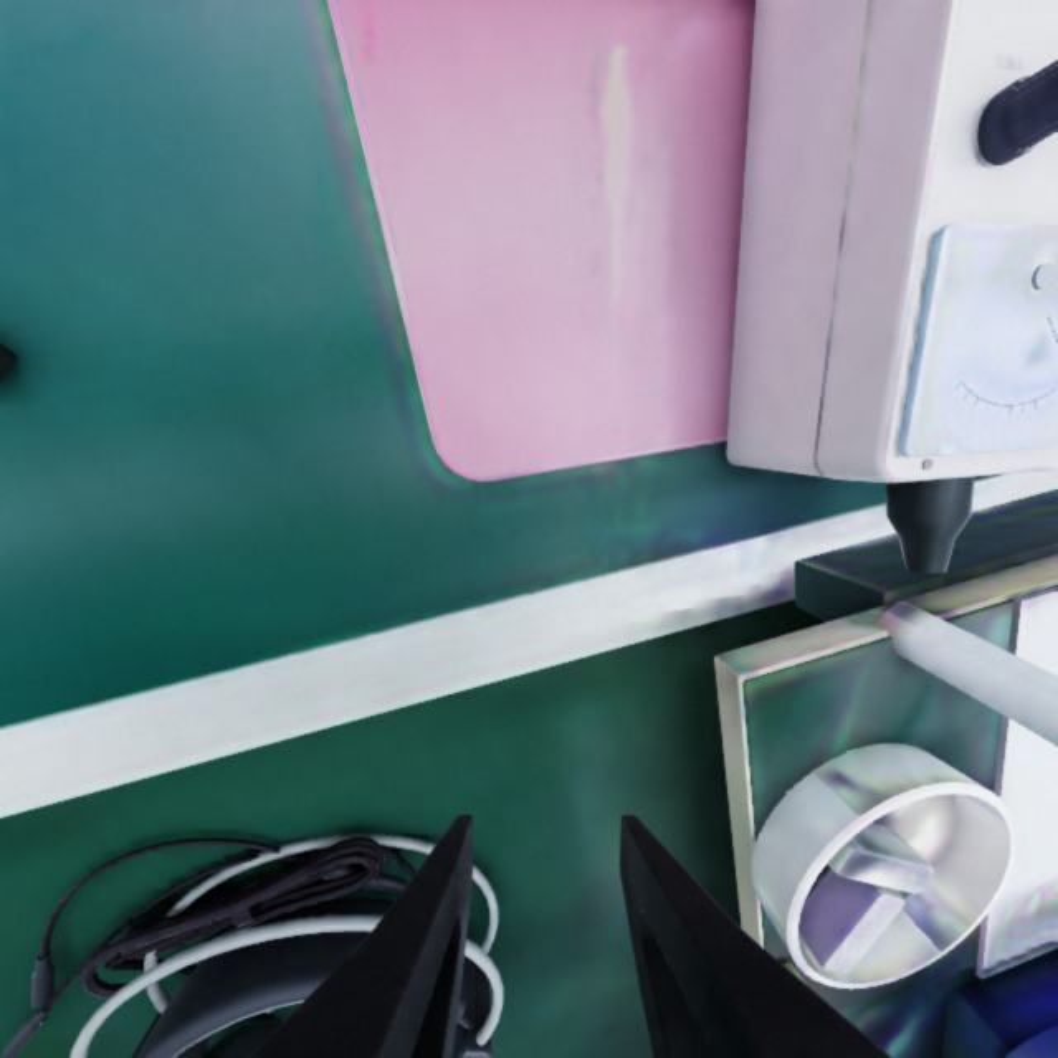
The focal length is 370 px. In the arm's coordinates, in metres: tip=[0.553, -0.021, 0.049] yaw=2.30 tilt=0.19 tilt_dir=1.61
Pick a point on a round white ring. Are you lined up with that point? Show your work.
Round white ring: pixel (888, 777)
Where the gripper would land: (506, 629)
Gap right in the picture ≈ 0.125 m
Gap up in the picture ≈ -0.027 m
Picture right, in the arm's axes = (cos(yaw), sin(yaw)) = (cos(2.30), sin(2.30)) = (-0.666, 0.746)
Picture up, in the arm's axes = (-sin(yaw), cos(yaw)) = (-0.746, -0.666)
Move = gap right × picture right + gap up × picture up = 0.125 × (-0.666, 0.746) + (-0.027) × (-0.746, -0.666) = (-0.063, 0.111) m
Target = tip + move = (0.553, -0.021) + (-0.063, 0.111) = (0.490, 0.090) m
Distance to move = √((-0.063)² + 0.111²) = 0.128 m
Lined up (within 0.02 m)? 0.128 ≥ 0.02, so no
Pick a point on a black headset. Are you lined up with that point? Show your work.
Black headset: pixel (275, 911)
Where the gripper would land: (506, 629)
Gap right in the picture ≈ -0.114 m
Gap up in the picture ≈ -0.135 m
Picture right, in the arm's axes = (cos(yaw), sin(yaw)) = (cos(2.30), sin(2.30)) = (-0.666, 0.746)
Picture up, in the arm's axes = (-sin(yaw), cos(yaw)) = (-0.746, -0.666)
Move = gap right × picture right + gap up × picture up = -0.114 × (-0.666, 0.746) + (-0.135) × (-0.746, -0.666) = (0.177, 0.005) m
Target = tip + move = (0.553, -0.021) + (0.177, 0.005) = (0.730, -0.016) m
Distance to move = √(0.177² + 0.005²) = 0.177 m
Lined up (within 0.02 m)? 0.177 ≥ 0.02, so no
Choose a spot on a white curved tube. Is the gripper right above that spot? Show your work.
White curved tube: pixel (989, 678)
Where the gripper would land: (506, 629)
Gap right in the picture ≈ 0.140 m
Gap up in the picture ≈ 0.016 m, after correcting for the viewing angle (in raw pixels, the point is below the landing spot)
Picture right, in the arm's axes = (cos(yaw), sin(yaw)) = (cos(2.30), sin(2.30)) = (-0.666, 0.746)
Picture up, in the arm's axes = (-sin(yaw), cos(yaw)) = (-0.746, -0.666)
Move = gap right × picture right + gap up × picture up = 0.140 × (-0.666, 0.746) + 0.016 × (-0.746, -0.666) = (-0.105, 0.094) m
Target = tip + move = (0.553, -0.021) + (-0.105, 0.094) = (0.448, 0.073) m
Distance to move = √((-0.105)² + 0.094²) = 0.141 m
Lined up (within 0.02 m)? 0.141 ≥ 0.02, so no
